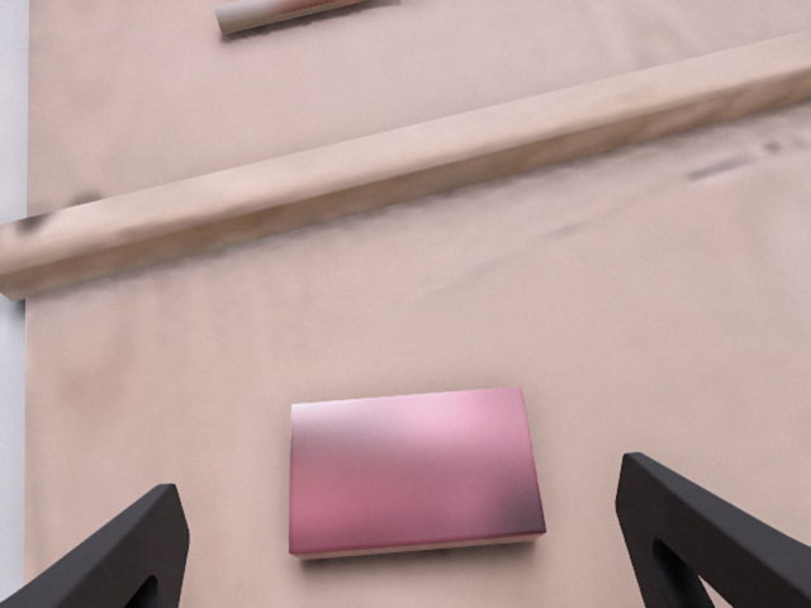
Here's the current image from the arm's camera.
**Question:** From where the fingers are now, what move reaches the point at (686, 74)? Give all three directions. In mm, please. Format: JSON Positive means right and down and forward.
**Answer:** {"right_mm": 101, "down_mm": -59, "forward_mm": 125}

**Question:** Side offset from my fingertips to the eraser at pixel (406, 465) (mm)? Format: JSON Positive means right.
**Answer:** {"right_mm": 2}

**Question:** You're looking through the wrist camera. How would you move to aim straight at the point at (227, 255) (mm)? Format: JSON Use signs: + is right and down.
**Answer:** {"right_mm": -50, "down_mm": -10}

